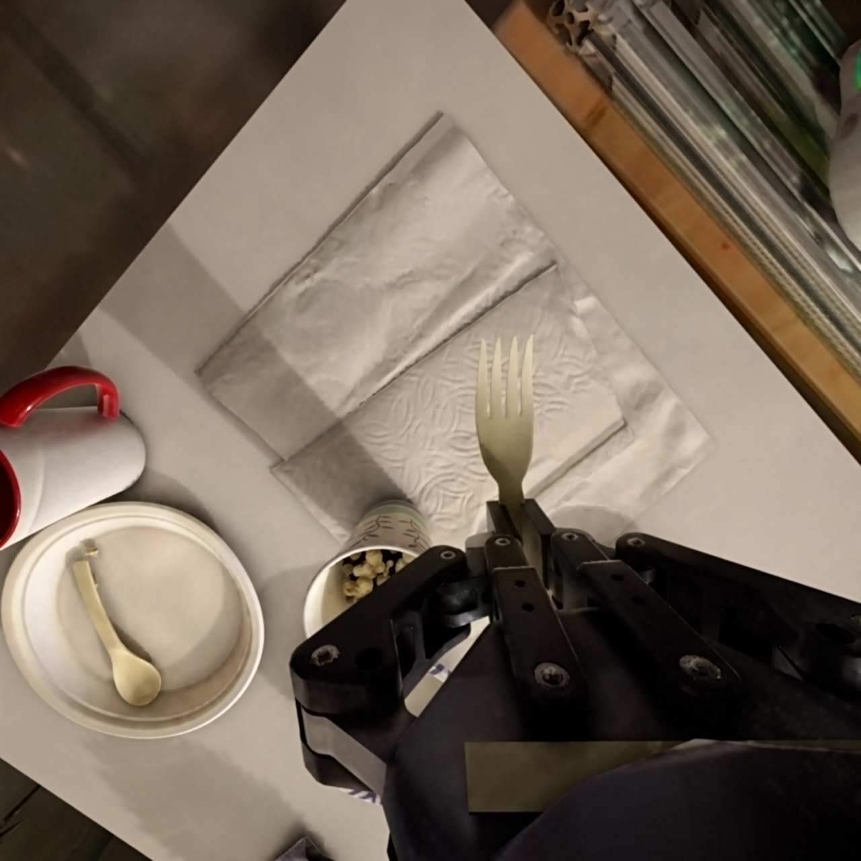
Input: Before grasping the white mug near (96,462), what lateral and vertical alignment move is needed (centimetres)?
Output: 27.3 cm to the left and 0.1 cm up
Input: Before grasping the beige spoon near (143,686), what lateral and vertical alignment move is needed (centimetres)?
Output: 30.1 cm to the left and 22.3 cm down
Input: Up or down in the image to point at the white paper towel near (478,249)?
Output: up
Input: how far do I still have to push forward to be even with the beige spoon near (143,686)
(Unit: centimetres)
Output: approximately 13.5 cm
Input: The white mug near (96,462) is how far from the camera (centimetres)?
Output: approximately 26.3 cm
